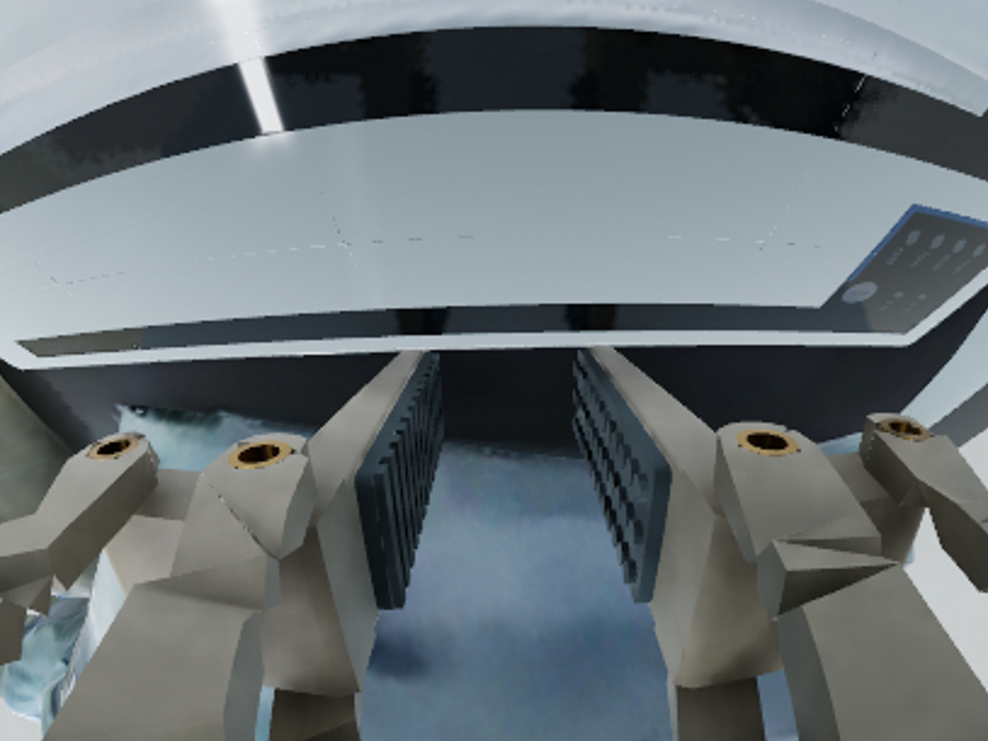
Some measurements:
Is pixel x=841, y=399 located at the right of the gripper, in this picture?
Yes
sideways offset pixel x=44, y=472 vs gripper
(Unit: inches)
6.8 inches left.
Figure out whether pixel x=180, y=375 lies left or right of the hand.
The answer is left.
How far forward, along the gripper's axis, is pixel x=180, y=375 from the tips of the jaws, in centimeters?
0.9 centimeters in the pointing direction.
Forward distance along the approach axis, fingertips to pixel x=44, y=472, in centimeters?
Pixel x=44, y=472 is 2.0 centimeters ahead.
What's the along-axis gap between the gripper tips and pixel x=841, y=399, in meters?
0.020 meters along the approach axis.
